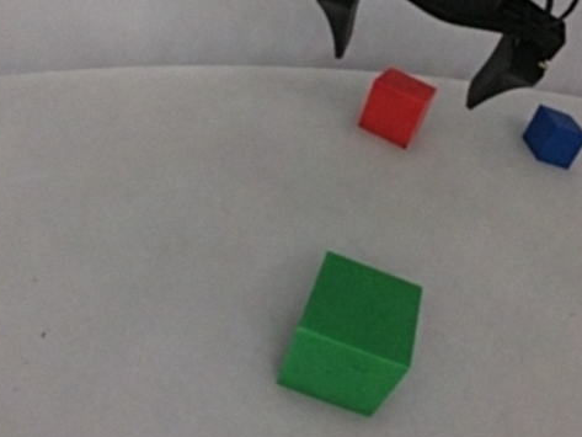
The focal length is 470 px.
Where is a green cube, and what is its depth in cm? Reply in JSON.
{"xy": [366, 309], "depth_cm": 20.6}
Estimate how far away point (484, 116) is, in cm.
55.1
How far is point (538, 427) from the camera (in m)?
0.240
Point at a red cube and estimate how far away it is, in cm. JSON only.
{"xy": [407, 108], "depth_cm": 40.3}
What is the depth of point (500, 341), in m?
0.283
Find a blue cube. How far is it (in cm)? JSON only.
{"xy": [553, 139], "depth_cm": 48.5}
